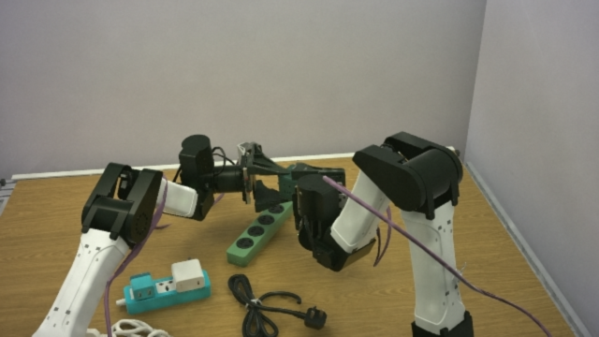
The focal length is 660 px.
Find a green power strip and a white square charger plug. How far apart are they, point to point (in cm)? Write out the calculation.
Green power strip: at (259, 239), depth ≈ 135.0 cm
White square charger plug: at (182, 281), depth ≈ 119.7 cm
Difference across the image ≈ 14.4 cm
Depth difference = 135.0 - 119.7 = 15.3 cm
Distance = √(difference across the image² + depth difference²) = √(14.4² + 15.3²) = 21.0 cm
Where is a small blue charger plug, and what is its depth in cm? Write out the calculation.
Pixel: (147, 290)
Opposite edges: (139, 274), (145, 298)
Span in pixels = √((145 - 139)² + (298 - 274)²) = 25 px
Real span ≈ 4.6 cm
Distance = focal length · real span / span in pixels = 660 · 4.6 / 25 = 121.4 cm
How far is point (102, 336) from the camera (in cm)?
112.3
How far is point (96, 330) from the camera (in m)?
1.130
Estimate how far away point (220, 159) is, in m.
1.686
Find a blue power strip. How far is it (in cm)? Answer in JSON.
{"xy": [163, 299], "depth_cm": 120.6}
